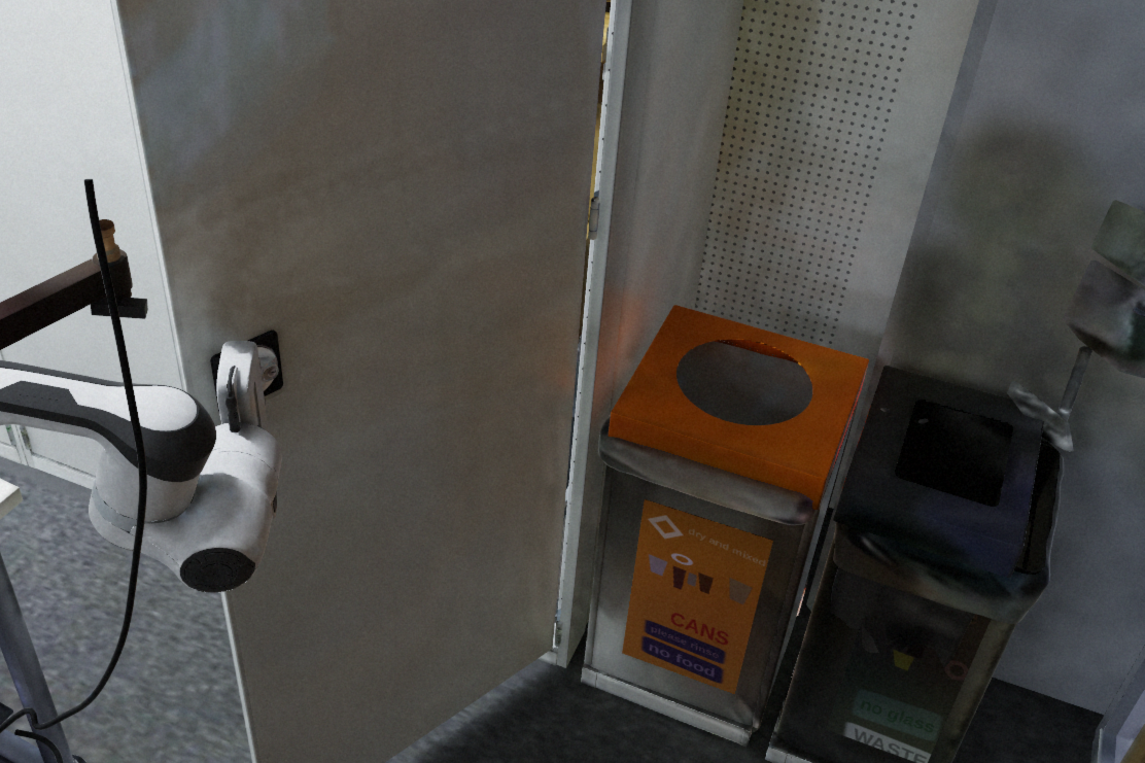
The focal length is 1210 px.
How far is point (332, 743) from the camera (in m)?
1.96
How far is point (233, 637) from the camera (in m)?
1.65
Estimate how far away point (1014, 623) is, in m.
1.77
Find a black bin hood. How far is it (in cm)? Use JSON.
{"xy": [951, 517], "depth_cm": 170.5}
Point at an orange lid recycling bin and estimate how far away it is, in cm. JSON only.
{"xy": [738, 582], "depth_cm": 197.4}
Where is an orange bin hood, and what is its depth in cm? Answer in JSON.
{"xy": [761, 454], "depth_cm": 179.9}
